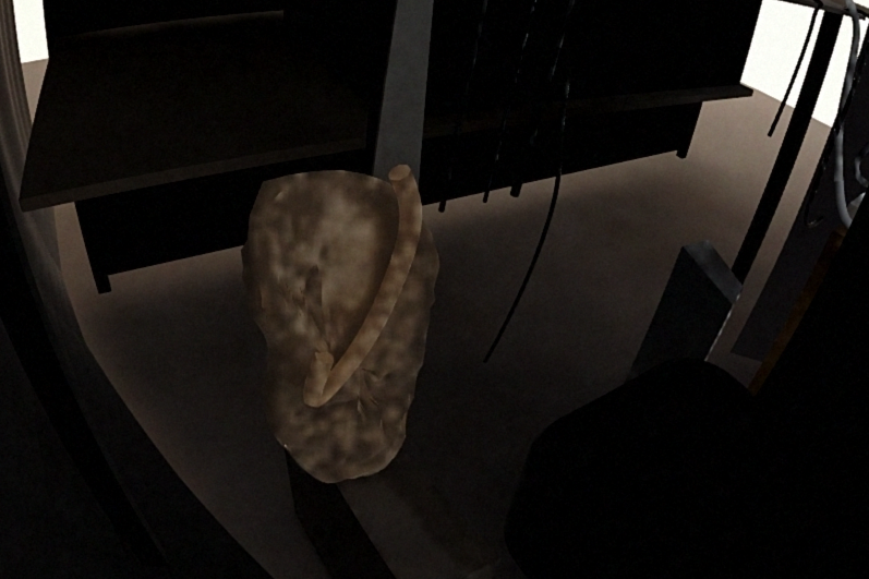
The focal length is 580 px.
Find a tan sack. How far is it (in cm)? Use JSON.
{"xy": [328, 340], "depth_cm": 33.3}
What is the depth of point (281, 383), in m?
0.366
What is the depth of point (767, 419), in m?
0.207
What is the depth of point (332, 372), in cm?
33.8
